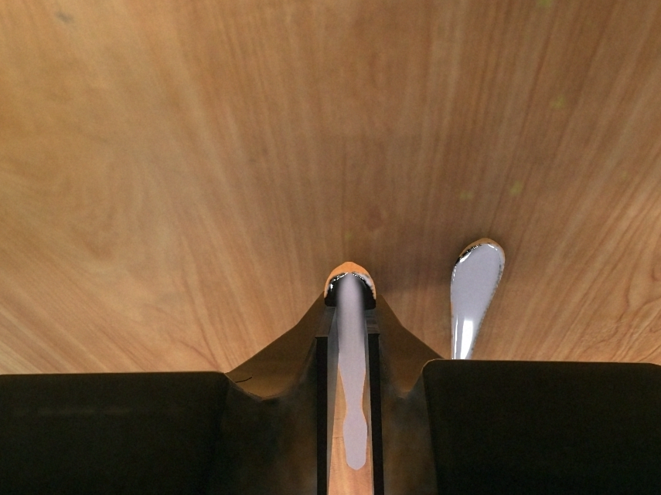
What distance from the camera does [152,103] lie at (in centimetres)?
10.8

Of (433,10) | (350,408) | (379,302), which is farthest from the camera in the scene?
(350,408)

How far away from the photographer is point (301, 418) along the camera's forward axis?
8.1 centimetres

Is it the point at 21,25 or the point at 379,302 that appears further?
the point at 379,302

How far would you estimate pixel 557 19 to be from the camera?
90 mm

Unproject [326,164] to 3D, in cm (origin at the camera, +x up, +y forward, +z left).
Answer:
(2.2, 11.8, 0.1)

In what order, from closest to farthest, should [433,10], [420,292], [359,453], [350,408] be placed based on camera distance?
[433,10] < [420,292] < [350,408] < [359,453]

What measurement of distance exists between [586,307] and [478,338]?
1.70 inches

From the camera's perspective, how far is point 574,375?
0.116 ft

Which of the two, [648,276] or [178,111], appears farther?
[648,276]

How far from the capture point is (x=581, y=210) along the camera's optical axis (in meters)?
0.127

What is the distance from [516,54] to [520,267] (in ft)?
0.246

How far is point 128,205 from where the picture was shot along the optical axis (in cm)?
13.2

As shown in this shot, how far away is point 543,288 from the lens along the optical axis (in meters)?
0.154

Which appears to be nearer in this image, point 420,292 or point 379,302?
point 379,302

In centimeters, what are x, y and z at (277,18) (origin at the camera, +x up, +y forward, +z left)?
(4.7, 9.2, 1.1)

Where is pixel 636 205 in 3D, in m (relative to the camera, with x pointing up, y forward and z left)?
(0.012, 0.124, -0.090)

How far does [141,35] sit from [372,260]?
8.8 centimetres

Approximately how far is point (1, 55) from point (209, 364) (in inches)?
5.54

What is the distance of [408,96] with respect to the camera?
103mm

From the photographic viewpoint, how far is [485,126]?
0.354 ft

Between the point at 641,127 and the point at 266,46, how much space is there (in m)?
0.093

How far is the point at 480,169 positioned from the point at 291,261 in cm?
6.7
